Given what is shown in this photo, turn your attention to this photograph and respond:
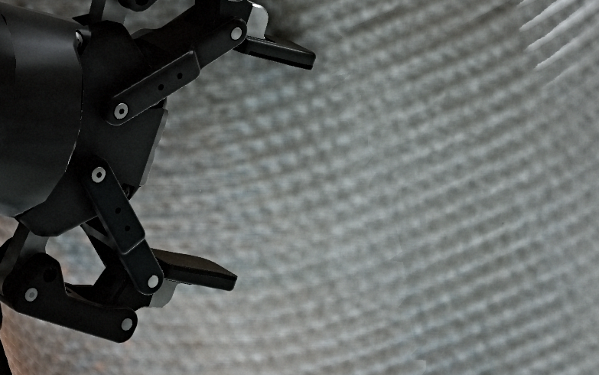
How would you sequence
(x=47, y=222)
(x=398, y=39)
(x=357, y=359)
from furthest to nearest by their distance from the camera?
(x=357, y=359)
(x=398, y=39)
(x=47, y=222)

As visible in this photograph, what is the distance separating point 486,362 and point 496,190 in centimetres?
7.9

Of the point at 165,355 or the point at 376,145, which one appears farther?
the point at 165,355

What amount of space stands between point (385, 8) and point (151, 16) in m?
0.093

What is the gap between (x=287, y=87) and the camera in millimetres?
890

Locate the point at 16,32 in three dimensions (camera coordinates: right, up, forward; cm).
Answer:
(-9.7, 5.3, 76.9)

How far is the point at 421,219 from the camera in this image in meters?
0.920

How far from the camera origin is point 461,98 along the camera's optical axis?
2.968 feet

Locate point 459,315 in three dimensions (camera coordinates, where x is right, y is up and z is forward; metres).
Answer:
(0.068, -0.054, 0.941)

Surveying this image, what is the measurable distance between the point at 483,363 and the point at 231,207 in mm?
131

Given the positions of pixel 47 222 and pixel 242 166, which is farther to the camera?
pixel 242 166

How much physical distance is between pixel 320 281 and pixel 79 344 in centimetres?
12.7

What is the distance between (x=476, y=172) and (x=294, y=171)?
0.248 feet

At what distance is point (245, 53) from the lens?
2.769ft

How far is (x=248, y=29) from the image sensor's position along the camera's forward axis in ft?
2.770

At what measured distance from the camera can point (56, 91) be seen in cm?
77.2

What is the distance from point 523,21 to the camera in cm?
90.4

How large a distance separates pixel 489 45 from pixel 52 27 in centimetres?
20.0

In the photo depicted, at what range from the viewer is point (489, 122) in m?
0.912

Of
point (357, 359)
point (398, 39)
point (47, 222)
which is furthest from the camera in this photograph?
point (357, 359)

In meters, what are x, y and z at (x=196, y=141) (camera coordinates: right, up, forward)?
(-0.042, 0.018, 0.906)

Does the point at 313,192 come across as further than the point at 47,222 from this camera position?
Yes

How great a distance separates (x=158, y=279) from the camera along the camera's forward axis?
33.51 inches
